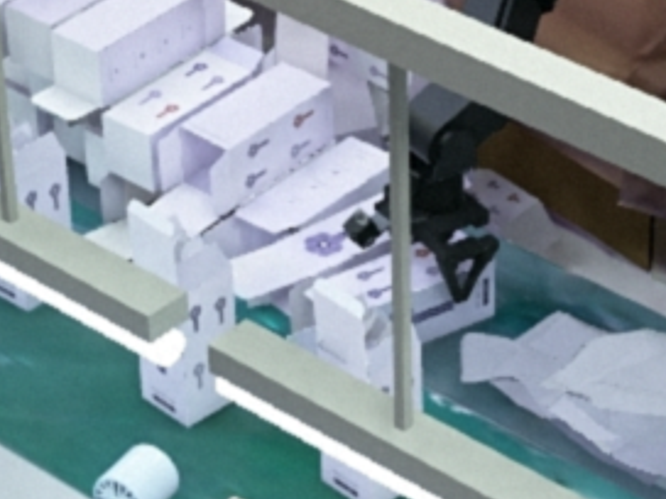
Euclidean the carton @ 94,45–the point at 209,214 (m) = 0.22
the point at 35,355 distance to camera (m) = 3.29
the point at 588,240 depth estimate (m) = 4.70
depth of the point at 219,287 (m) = 3.12
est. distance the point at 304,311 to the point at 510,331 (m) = 0.21
